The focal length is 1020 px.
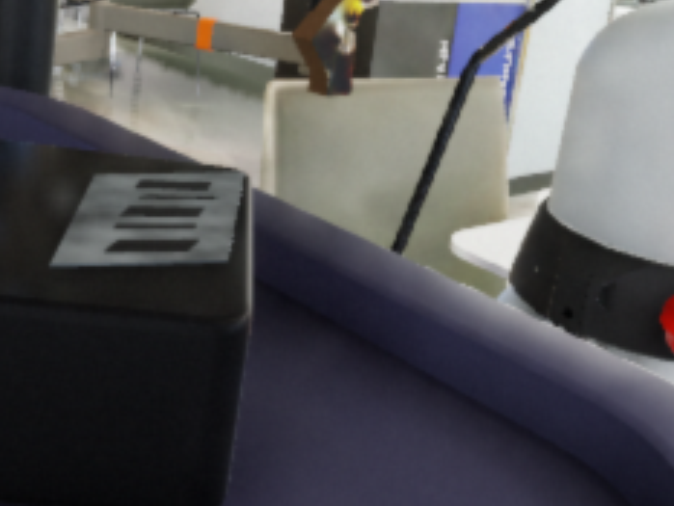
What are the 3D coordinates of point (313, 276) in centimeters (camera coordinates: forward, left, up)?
(28.4, 0.6, -0.6)

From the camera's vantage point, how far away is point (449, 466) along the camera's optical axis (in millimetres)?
218

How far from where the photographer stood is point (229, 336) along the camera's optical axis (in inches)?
6.87

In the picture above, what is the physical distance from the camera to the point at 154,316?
6.75 inches

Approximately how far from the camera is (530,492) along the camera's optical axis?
0.700 feet

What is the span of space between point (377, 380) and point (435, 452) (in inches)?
1.25

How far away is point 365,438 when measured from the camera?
22.4cm

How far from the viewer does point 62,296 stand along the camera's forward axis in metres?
0.173

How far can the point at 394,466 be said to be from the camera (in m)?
0.215

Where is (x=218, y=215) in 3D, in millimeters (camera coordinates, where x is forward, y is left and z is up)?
(222, 26, 8)

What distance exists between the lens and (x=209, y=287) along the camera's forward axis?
7.31 inches

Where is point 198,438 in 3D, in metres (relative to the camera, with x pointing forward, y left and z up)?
(0.179, 0.024, -0.031)

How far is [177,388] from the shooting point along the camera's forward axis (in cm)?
17.6
